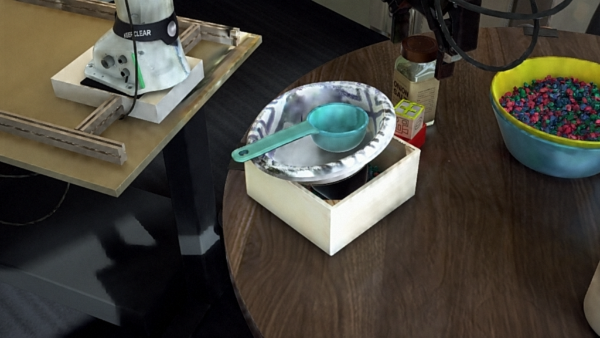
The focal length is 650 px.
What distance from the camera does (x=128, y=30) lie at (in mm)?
1256

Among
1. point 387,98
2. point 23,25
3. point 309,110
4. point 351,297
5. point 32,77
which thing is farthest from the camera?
point 23,25

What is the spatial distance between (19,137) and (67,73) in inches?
7.12

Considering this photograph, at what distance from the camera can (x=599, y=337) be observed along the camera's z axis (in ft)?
1.85

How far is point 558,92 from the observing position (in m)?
0.77

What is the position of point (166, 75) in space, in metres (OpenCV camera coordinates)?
(-0.270, -0.188, 1.315)

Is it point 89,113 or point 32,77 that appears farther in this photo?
point 32,77

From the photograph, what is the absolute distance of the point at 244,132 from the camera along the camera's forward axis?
2.55 meters

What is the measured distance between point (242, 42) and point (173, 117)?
0.33 meters

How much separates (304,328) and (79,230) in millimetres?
1418

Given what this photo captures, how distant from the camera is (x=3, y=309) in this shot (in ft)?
6.15

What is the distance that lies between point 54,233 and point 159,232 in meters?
0.30

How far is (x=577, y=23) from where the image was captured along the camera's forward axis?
7.732 feet

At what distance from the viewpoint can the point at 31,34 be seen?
1611 millimetres

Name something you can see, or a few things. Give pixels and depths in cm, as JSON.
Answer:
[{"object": "teal measuring scoop", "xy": [337, 129], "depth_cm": 69.1}, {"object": "blue bowl", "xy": [544, 162], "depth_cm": 70.5}, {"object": "wooden cube block", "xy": [408, 124], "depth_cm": 72.9}, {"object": "yellow bowl", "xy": [591, 74], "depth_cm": 77.9}, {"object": "cream box", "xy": [353, 221], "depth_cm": 63.8}]

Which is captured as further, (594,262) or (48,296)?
(48,296)

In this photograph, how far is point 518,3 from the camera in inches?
98.41

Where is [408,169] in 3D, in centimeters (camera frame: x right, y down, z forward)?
(11.2, 0.0, 67.1)
